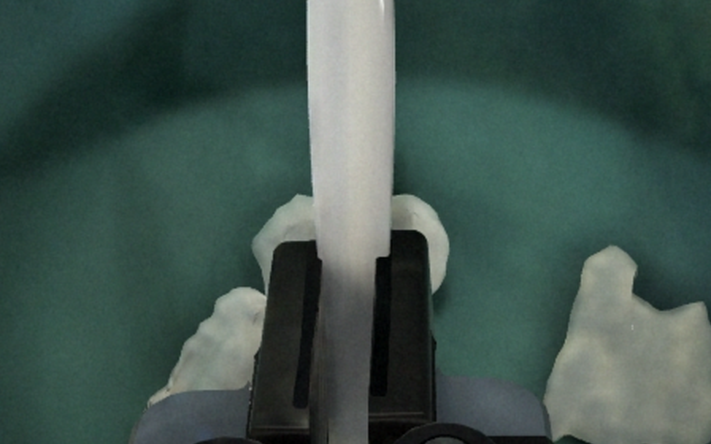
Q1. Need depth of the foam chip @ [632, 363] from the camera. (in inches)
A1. 7.8 in

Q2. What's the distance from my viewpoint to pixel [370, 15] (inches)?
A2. 5.7 in

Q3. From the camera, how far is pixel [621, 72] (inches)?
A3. 7.7 in

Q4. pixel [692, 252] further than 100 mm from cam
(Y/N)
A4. Y

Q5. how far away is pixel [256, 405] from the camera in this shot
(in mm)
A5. 135 mm

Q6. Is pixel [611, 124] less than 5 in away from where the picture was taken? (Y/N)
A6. N

